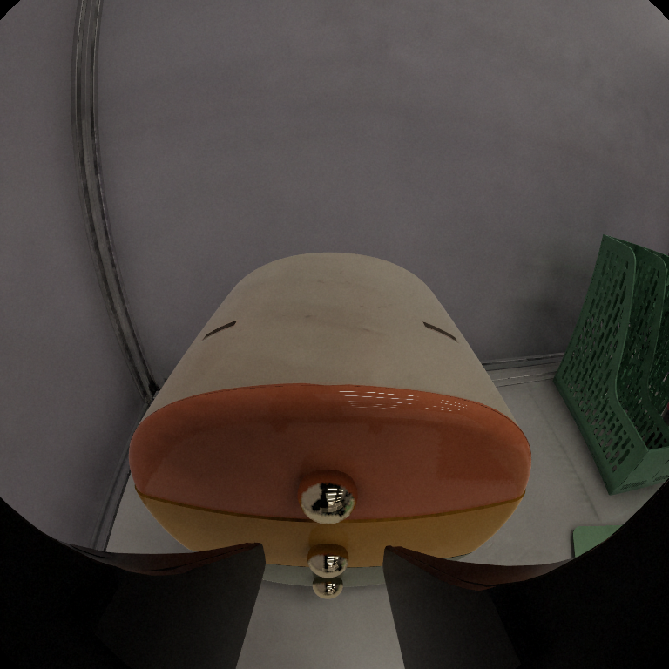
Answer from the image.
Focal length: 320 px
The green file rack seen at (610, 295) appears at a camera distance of 13.2 in.
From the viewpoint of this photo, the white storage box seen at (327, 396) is 3.9 in away.
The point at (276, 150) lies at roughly 13.7 in from the camera.
